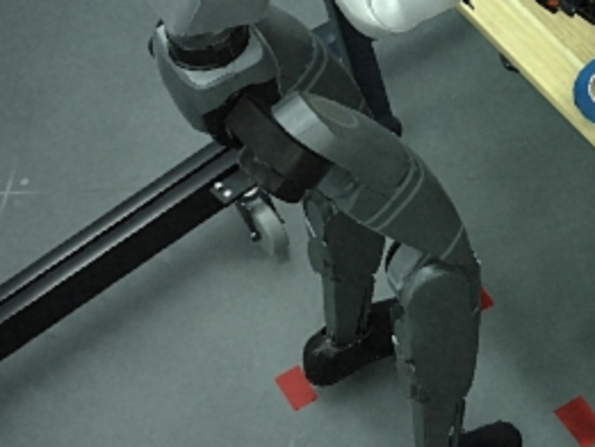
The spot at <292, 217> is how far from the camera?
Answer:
5.04 m
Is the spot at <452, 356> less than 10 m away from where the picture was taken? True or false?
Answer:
true
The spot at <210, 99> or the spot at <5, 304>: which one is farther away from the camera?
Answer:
the spot at <5, 304>
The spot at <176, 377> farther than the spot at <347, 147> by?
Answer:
0.71 m
